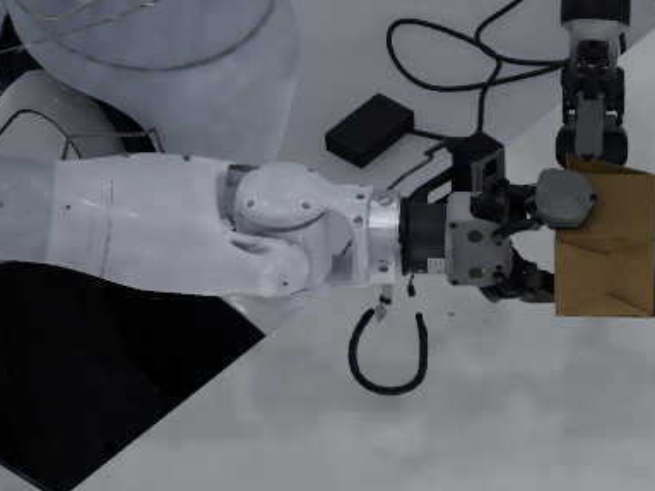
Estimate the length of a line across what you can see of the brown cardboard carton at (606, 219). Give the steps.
Real size ≈ 12.5 cm
Endpoints: (605, 316), (608, 162)
Size in the image = √((608 − 605)² + (316 − 162)²) = 154 px
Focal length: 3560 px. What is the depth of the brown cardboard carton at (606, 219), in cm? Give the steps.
Depth = focal length × real size / size in the image = 3560 × 12.5 / 154 = 289.0 cm
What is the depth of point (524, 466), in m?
2.932
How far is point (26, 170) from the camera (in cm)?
279.8
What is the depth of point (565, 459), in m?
2.936
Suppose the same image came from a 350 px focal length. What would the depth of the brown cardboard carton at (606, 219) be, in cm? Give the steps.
Depth = focal length × real size / size in the image = 350 × 12.5 / 154 = 28.4 cm
